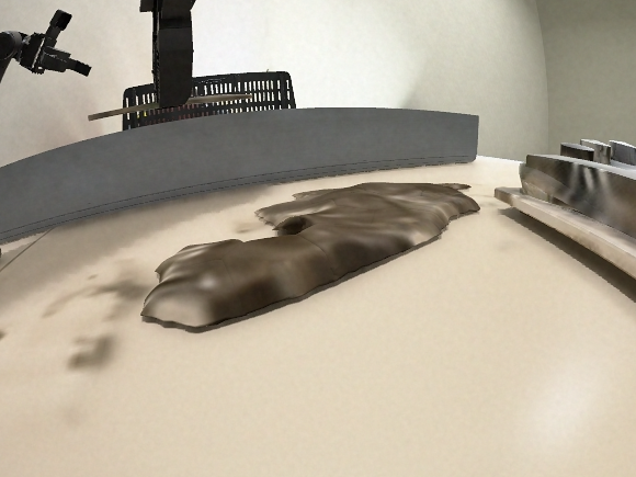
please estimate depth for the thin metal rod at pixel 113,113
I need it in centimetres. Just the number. 18.4
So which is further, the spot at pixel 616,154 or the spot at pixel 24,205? spot at pixel 24,205
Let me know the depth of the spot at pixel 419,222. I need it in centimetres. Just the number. 7.5
